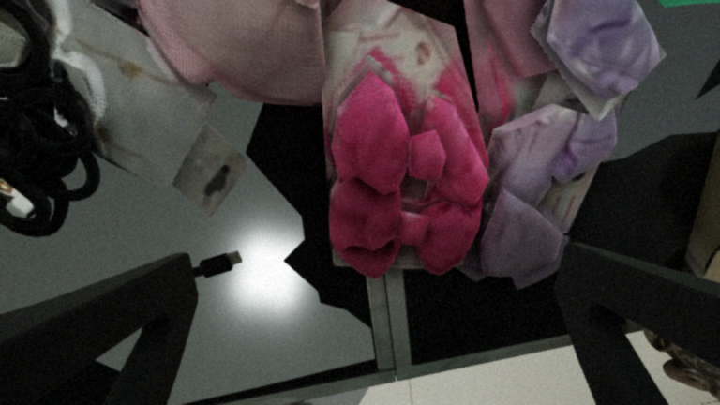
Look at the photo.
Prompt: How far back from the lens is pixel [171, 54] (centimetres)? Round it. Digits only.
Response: 16

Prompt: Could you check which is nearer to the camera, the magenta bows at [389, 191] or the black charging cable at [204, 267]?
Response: magenta bows

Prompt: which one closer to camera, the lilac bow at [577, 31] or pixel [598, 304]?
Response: pixel [598, 304]

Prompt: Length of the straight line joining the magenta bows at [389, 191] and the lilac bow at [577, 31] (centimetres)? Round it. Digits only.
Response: 9

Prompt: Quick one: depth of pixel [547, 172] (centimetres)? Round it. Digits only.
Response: 20

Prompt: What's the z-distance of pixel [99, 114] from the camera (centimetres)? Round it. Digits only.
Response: 18

